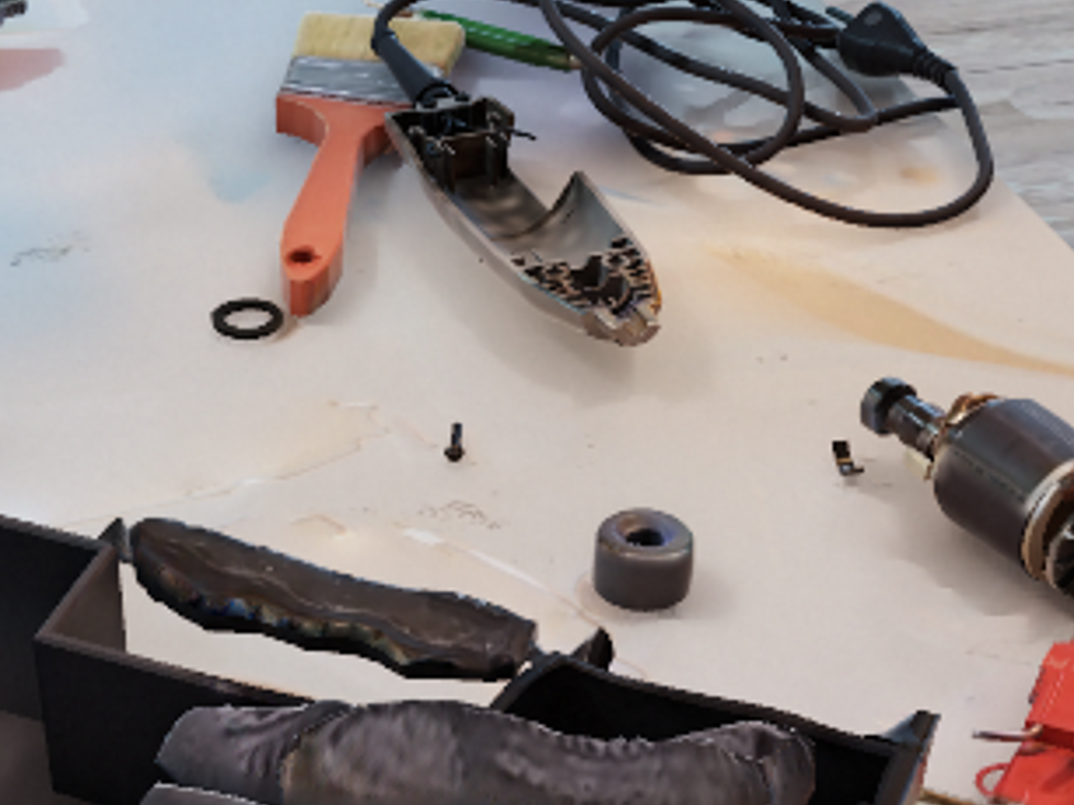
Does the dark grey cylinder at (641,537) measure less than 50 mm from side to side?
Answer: Yes
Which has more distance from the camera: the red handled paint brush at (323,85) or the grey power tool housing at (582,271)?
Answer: The red handled paint brush
